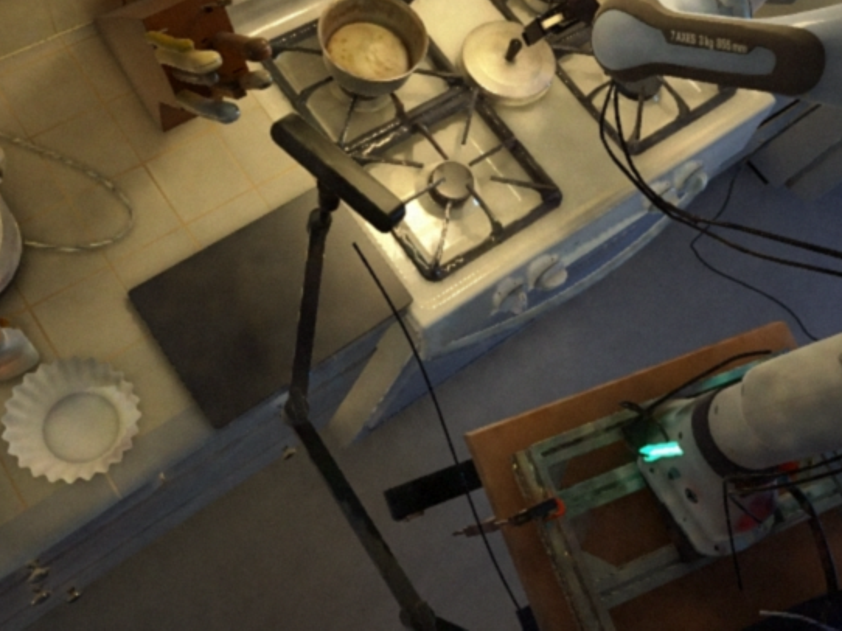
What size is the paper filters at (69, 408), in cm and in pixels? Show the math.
Physical size ≈ 13.5 cm
Endpoints: (65, 360), (76, 478)
Apparent size = √((76 - 65)² + (478 - 360)²) = 119 px
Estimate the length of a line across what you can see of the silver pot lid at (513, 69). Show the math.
Physical size ≈ 15.4 cm
Endpoints: (468, 34), (544, 93)
Apparent size = √((544 - 468)² + (93 - 34)²) = 96 px
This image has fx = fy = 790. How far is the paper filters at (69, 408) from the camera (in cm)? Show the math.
Distance from the camera = focal length · physical size / apparent size = 790 · 13.5 / 119 = 89.6 cm
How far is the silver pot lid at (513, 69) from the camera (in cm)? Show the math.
Distance from the camera = focal length · physical size / apparent size = 790 · 15.4 / 96 = 126.7 cm
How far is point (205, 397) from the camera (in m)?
0.979
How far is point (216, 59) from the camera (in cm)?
84.5
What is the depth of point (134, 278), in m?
1.032
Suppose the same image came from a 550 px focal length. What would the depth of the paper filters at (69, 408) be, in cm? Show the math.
Distance from the camera = focal length · physical size / apparent size = 550 · 13.5 / 119 = 62.4 cm
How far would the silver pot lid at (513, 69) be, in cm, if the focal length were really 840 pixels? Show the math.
Distance from the camera = focal length · physical size / apparent size = 840 · 15.4 / 96 = 134.8 cm
